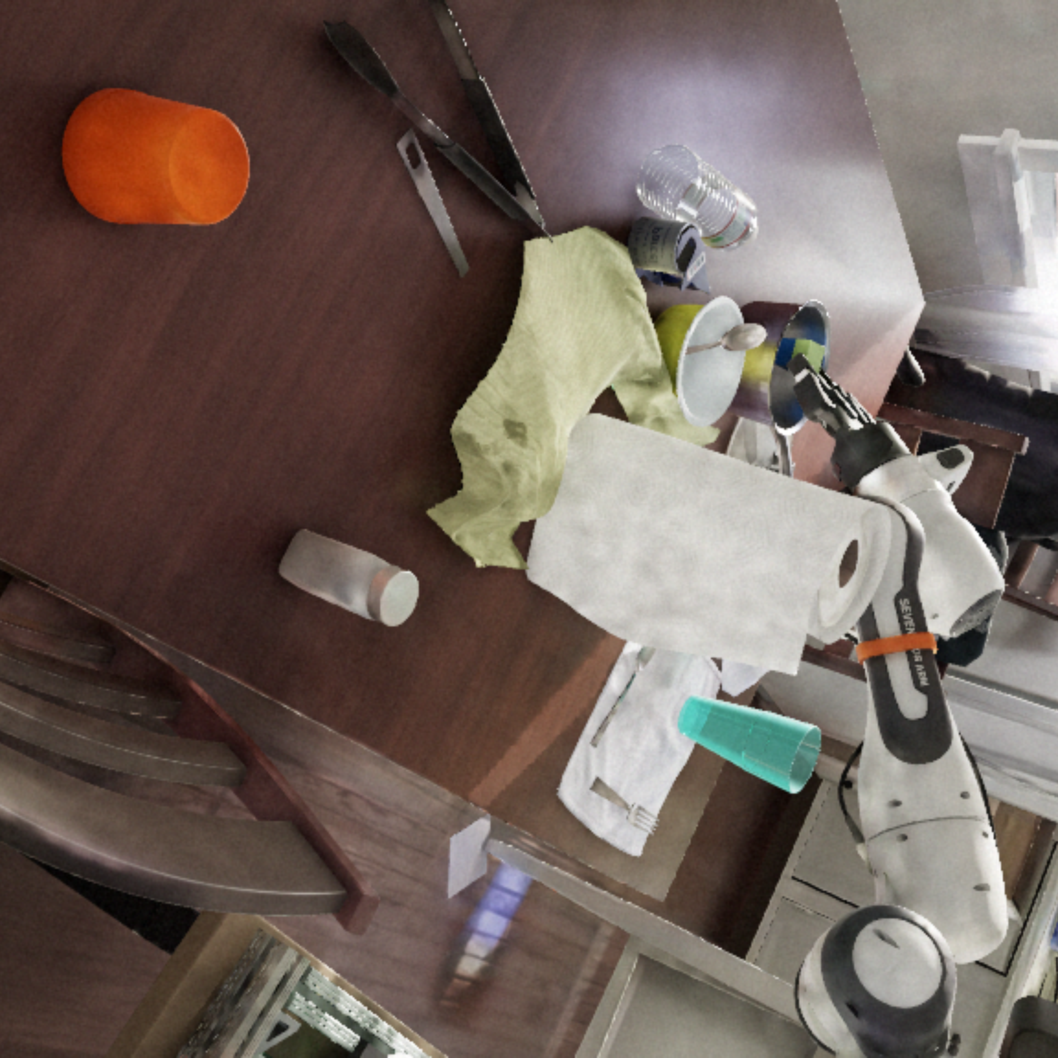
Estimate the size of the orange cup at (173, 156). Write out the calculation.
True size ~ 10.6 cm
Endpoints: (62, 156), (247, 156)
Apparent size = 247 - 62 = 185 px
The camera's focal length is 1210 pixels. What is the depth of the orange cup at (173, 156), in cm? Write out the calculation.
Depth = focal length * true size / apparent size = 1210 * 10.6 / 185 = 69.3 cm
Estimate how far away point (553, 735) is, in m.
1.316
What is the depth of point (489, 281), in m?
1.026
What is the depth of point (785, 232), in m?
1.435
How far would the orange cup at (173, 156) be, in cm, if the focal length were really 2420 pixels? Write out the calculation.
Depth = focal length * true size / apparent size = 2420 * 10.6 / 185 = 138.7 cm
